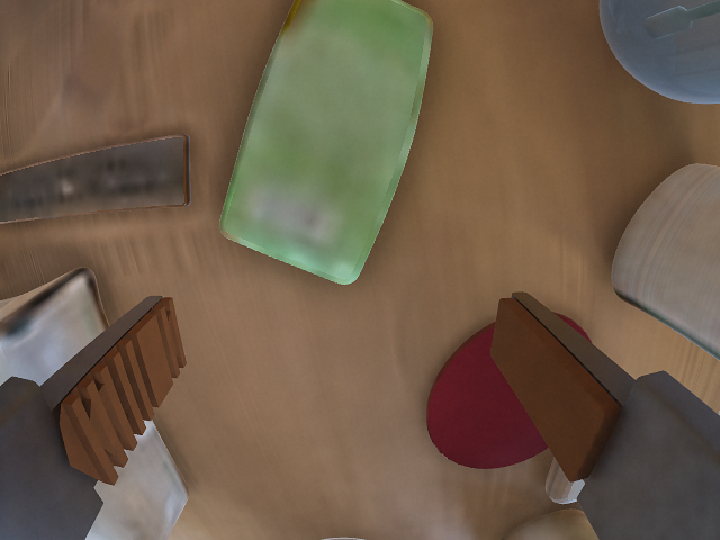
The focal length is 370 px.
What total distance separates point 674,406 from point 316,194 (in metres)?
0.101

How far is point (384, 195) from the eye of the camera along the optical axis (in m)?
0.109

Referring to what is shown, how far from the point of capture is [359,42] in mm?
95

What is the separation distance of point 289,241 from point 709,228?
14.0 centimetres

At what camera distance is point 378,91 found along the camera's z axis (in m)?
0.100

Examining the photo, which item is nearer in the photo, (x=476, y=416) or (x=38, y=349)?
(x=38, y=349)

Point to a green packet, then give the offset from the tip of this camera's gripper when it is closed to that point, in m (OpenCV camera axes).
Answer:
(342, 165), offset (0.000, -0.044, 0.033)

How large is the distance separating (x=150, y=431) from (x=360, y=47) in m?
0.179

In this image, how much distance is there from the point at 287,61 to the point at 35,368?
0.426 ft

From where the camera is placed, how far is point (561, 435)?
0.045m

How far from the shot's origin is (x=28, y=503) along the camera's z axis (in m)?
0.024

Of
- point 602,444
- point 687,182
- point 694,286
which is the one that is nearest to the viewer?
point 602,444

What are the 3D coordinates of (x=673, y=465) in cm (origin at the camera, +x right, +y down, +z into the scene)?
(3.4, 2.1, 2.5)

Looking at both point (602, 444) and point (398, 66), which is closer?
point (602, 444)

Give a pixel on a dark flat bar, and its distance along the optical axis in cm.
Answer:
[78,176], 11.1 cm

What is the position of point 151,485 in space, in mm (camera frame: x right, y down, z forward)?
(-95, 98, 128)

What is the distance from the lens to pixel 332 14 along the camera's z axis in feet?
0.303

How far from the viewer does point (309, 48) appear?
96 mm

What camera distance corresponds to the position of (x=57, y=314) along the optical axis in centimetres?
9.9
